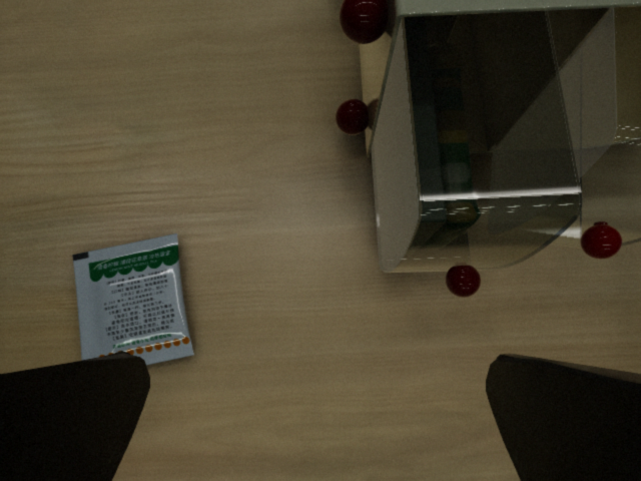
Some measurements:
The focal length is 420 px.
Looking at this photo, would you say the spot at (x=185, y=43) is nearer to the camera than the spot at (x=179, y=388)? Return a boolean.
false

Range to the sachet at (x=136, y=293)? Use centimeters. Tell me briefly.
The range from the camera to the sachet at (x=136, y=293) is 26 centimetres.

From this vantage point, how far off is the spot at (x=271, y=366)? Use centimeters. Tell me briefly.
From the lens, the spot at (x=271, y=366) is about 26 centimetres away.

